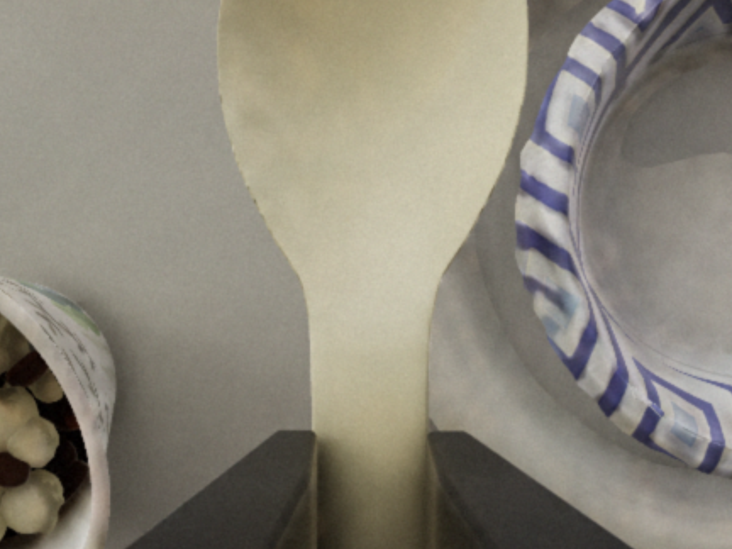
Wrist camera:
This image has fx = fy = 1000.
What's the z-distance of the spot at pixel (94, 365) from the camera in millimetres? Leave out the unit.
231
What's the z-distance of the spot at pixel (617, 293) from the camera in millimetres? Leave out the unit.
301
What's the z-distance of the spot at pixel (537, 427) from the camera in millimetres? Leave out the unit.
292
What's the z-distance of the spot at pixel (453, 468) from the camera in millimetres? Leave out the unit.
89
What's the z-distance of the spot at pixel (539, 46) from the camera in millimetres? Leave out the unit.
297
What's the z-distance of the spot at pixel (434, 129) from the camera in millimetres? Leave out the unit.
119
How far does the spot at pixel (537, 427) sit from the spot at pixel (94, 365) in millimetres? Leave out the unit.
131
Along the viewing direction, how far away is the spot at pixel (610, 351) in millimetres? Leave out the unit.
265
